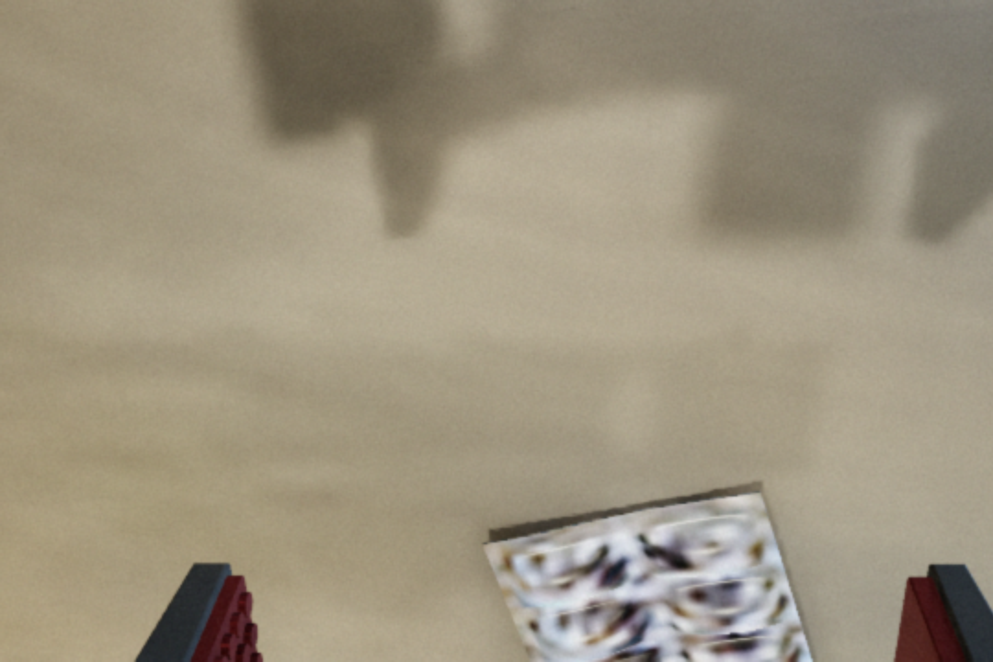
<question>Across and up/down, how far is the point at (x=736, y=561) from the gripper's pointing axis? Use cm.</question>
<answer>Right: 3.5 centimeters, down: 6.1 centimeters</answer>
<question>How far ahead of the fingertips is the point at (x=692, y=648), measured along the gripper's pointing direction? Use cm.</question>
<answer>~9.0 centimeters</answer>
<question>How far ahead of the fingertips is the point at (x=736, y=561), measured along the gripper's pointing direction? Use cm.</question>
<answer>~7.9 centimeters</answer>
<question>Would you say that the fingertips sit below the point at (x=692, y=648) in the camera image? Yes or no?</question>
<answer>No</answer>
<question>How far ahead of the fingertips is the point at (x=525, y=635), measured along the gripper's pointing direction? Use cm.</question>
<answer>~8.9 centimeters</answer>
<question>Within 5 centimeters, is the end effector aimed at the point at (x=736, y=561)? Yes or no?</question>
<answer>No</answer>
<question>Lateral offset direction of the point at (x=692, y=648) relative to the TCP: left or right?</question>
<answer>Right</answer>
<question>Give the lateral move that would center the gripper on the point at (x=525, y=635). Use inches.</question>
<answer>Left: 0.6 inches</answer>
